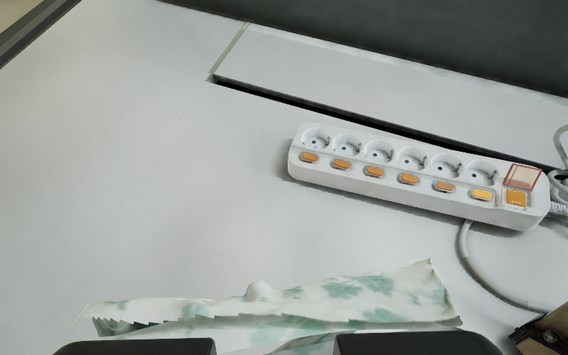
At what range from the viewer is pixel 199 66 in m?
0.675

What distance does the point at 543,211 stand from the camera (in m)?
0.458

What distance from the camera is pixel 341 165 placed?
1.656 ft

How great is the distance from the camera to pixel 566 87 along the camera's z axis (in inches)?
25.12

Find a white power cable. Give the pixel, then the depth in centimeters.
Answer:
(501, 294), 44.8 centimeters

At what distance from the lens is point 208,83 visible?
25.70 inches

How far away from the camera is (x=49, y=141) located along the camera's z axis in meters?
0.584

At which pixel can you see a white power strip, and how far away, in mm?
(446,175), 513 mm

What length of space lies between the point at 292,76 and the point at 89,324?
452mm

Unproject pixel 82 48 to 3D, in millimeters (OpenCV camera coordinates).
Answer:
(-351, -225, 704)

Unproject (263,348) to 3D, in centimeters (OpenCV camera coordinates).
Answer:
(-2.1, 17.9, 42.3)

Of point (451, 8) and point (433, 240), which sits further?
point (451, 8)

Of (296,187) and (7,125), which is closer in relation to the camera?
(296,187)

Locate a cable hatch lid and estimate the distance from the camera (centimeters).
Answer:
(268, 59), 68.4 centimeters

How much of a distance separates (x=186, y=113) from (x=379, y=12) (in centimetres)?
34.9

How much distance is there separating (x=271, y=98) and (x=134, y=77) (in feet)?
0.823

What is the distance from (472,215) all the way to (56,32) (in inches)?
29.42

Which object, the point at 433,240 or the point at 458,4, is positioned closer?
the point at 433,240

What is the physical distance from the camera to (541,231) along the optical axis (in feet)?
1.638

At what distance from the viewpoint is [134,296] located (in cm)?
45.5
